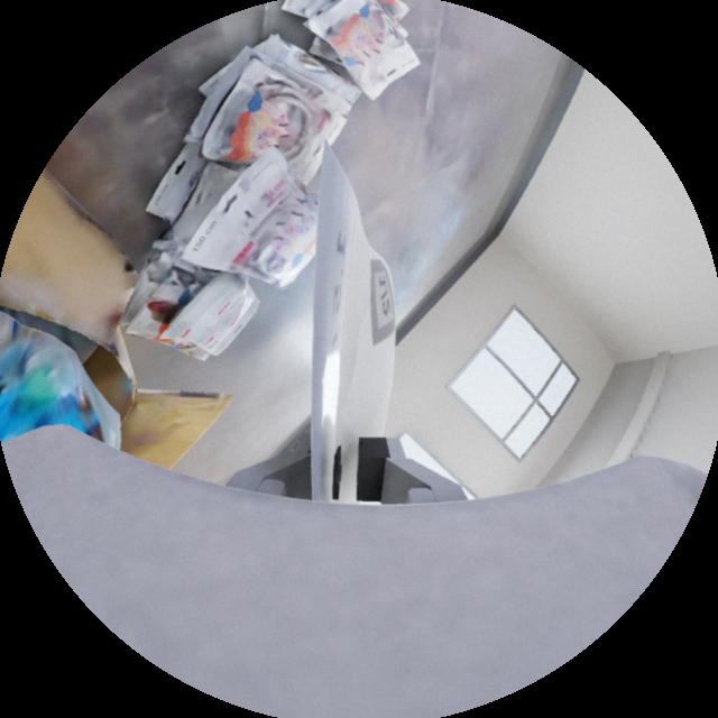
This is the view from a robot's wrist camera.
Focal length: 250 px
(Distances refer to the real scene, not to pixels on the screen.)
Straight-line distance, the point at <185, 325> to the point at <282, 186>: 10 in.
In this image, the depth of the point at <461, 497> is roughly 2 in.
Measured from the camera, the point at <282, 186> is 11 in away.
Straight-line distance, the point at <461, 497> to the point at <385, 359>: 2 in.
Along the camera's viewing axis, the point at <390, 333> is 4 in out.
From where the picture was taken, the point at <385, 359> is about 4 in away.
